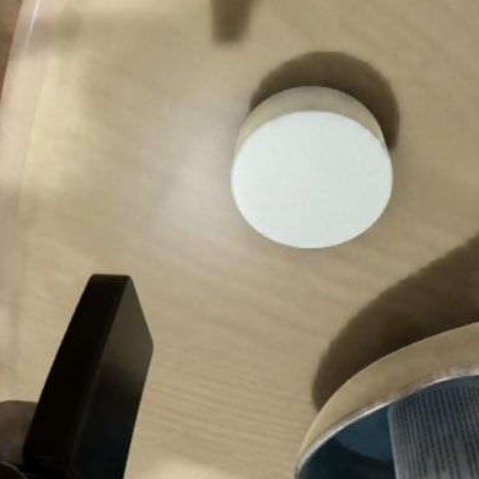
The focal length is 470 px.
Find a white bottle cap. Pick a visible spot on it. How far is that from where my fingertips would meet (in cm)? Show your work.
Where the fingertips would meet: at (332, 284), depth ≈ 8.8 cm
White bottle cap: at (342, 175), depth ≈ 12.3 cm
Ahead = object depth - fingertip depth = 12.3 - 8.8 = 3.5 cm
Right of the fingertips ≈ 0.5 cm
Down from the fingertips ≈ -2.2 cm
Distance = √(ahead² + right² + down²) = √(3.5² + 0.5² + (-2.2)²) = 4.2 cm
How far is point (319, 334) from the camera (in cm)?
18.3
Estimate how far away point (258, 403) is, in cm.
21.3
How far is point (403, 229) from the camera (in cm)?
15.4
